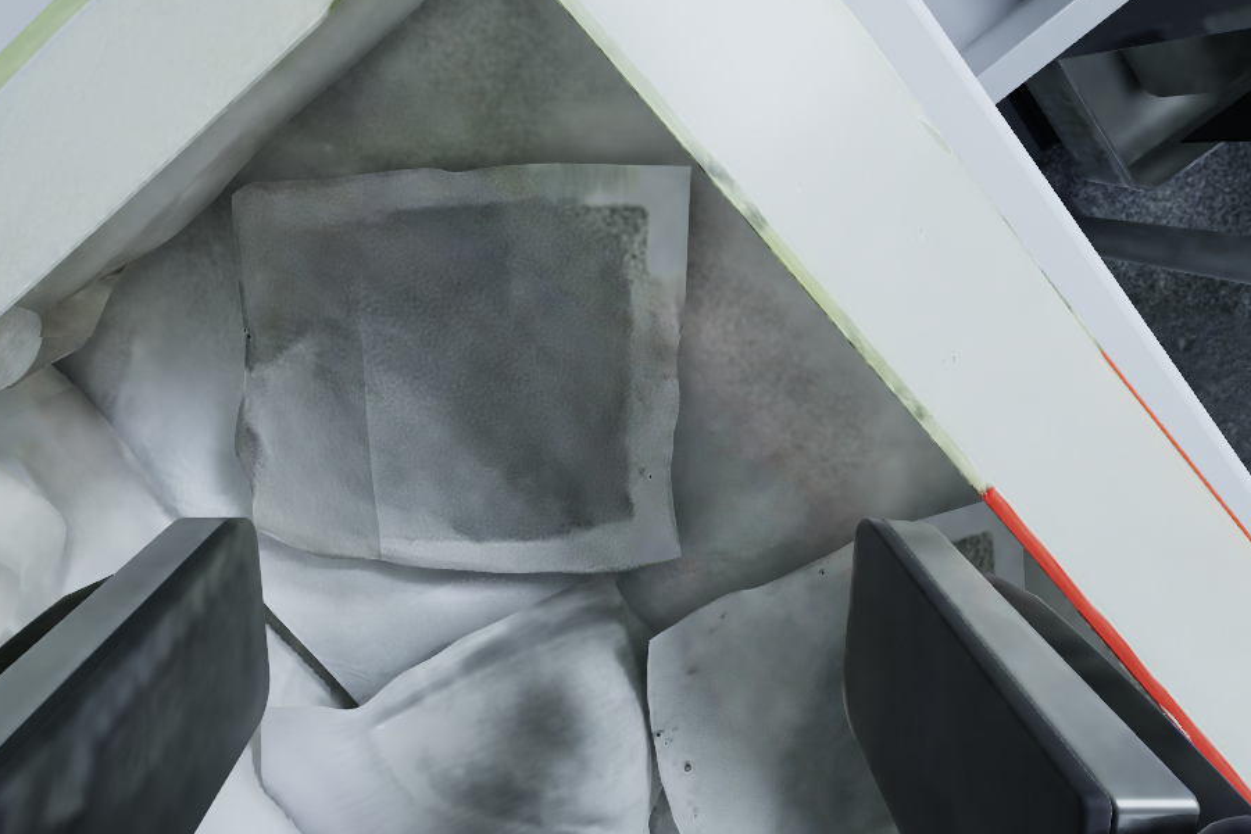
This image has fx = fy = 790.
What width must the gripper clear to close on the tea bag @ <481, 408>? In cm, please. 7.2 cm wide.
Depth of the tea box @ <147, 28> from the viewer? In cm, please. Around 7.0 cm.
Taking depth into account, what's the distance between the tea box @ <147, 28> and the tea bag @ <481, 408>? In cm, please. Straight line: 7.0 cm.
How far away does the tea bag @ <481, 408> sit from the point where this was shot? In cm, please. Looks like 12.3 cm.
